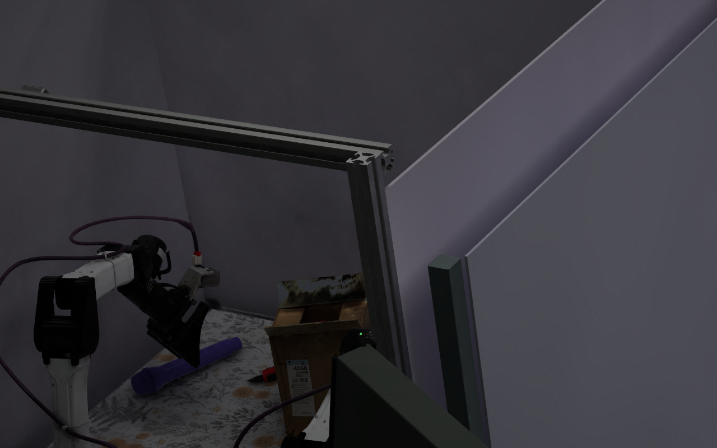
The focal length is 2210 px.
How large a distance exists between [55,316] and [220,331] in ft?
2.35

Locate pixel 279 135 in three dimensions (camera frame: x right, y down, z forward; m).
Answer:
(-0.096, -0.107, 2.674)

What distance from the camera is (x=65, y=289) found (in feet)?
12.08

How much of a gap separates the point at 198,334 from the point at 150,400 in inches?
9.43

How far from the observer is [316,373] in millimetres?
3891

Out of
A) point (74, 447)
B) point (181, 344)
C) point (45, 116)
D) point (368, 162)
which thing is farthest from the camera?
point (181, 344)

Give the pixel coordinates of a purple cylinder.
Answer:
(147, 384)

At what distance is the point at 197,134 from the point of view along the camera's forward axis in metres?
2.73

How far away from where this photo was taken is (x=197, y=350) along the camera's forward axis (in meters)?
3.98

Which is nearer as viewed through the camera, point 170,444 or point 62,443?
point 62,443

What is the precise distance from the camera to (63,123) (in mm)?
2856

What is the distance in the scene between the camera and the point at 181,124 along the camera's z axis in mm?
2742

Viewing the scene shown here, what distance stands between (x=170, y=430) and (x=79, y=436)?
0.40 meters

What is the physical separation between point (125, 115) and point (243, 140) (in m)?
0.19

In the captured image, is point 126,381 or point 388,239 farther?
point 126,381

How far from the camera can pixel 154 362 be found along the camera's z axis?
4.26m

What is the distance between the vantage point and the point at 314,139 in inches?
104.83

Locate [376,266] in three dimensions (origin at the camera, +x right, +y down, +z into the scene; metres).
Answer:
(0.021, 0.051, 2.633)
